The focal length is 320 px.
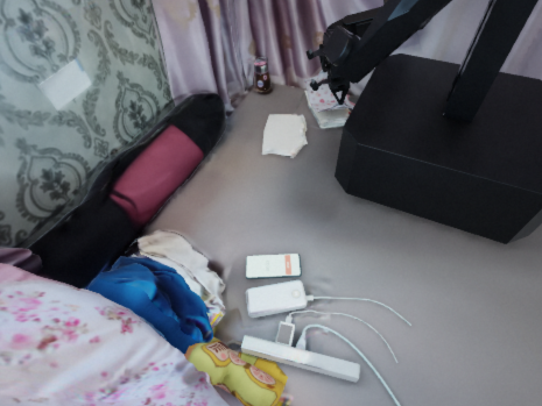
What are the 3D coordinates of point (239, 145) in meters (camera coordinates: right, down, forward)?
(-0.124, -0.227, 1.263)

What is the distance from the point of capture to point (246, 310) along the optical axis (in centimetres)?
81.5

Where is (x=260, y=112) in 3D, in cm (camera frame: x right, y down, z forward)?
(-4.5, -40.4, 141.0)

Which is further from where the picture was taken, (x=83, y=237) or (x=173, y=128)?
(x=173, y=128)

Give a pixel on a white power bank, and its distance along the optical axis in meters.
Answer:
(266, 298), 0.805 meters

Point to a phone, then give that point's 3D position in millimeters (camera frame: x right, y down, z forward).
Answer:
(268,262), at (-6, 169, 894)

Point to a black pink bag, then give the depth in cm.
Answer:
(141, 183), 98.3 cm

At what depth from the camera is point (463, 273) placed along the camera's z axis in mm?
871

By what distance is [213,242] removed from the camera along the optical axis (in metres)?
0.954

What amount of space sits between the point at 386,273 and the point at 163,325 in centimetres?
58.8

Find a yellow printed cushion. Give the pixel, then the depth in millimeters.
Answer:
(216,361), 651 millimeters

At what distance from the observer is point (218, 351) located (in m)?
0.675

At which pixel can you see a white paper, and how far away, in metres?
(72, 85), 0.866 metres

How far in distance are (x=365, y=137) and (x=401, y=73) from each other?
1.344ft

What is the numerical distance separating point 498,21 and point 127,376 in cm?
107.8

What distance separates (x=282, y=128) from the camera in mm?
1303

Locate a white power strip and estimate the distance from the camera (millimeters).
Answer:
(271, 349), 711 millimeters

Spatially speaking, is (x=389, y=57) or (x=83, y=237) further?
(x=389, y=57)

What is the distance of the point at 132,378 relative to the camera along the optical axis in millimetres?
524

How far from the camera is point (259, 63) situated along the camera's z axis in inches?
55.85

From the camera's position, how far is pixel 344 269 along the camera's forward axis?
88.1 centimetres

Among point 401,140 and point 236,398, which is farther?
point 401,140

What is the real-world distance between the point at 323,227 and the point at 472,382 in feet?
1.744
